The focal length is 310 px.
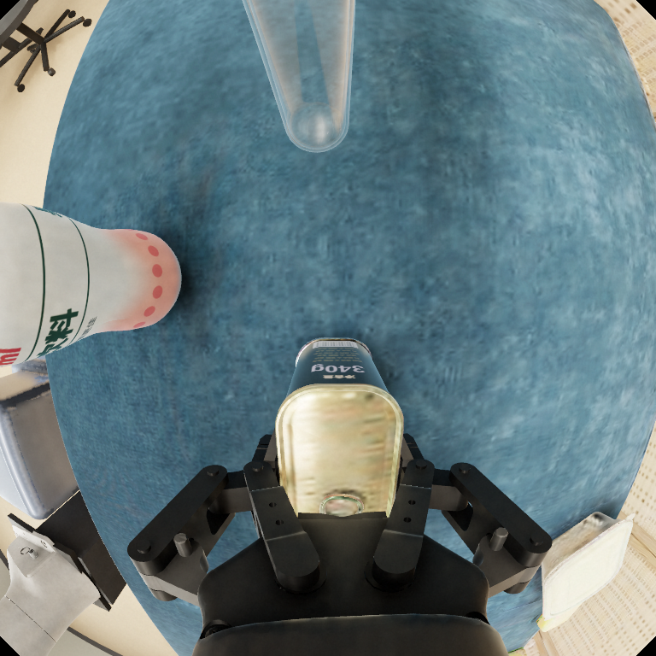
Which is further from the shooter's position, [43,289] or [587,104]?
[587,104]

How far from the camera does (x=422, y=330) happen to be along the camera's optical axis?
8.42 inches

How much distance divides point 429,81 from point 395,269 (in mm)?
163

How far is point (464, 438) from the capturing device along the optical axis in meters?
0.225

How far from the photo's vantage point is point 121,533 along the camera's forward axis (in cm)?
25.9

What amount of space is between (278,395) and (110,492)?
0.243 m

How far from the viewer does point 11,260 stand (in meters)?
0.063

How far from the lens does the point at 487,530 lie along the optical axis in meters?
0.084

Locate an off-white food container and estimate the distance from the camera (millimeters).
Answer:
[583, 562], 192 millimeters

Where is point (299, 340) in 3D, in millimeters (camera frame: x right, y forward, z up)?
(-20, 217, -9)

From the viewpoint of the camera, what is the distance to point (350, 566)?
0.070 m

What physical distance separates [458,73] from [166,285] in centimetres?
28.2

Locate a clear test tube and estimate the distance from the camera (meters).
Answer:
[301, 41], 0.038 meters

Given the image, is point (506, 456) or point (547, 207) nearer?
point (547, 207)

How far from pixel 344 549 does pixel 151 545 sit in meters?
0.061

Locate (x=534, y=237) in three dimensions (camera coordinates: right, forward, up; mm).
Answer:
(163, 200, 72)

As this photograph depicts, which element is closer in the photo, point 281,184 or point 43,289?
point 43,289

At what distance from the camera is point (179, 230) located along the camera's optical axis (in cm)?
20.9

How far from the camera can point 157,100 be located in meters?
0.192
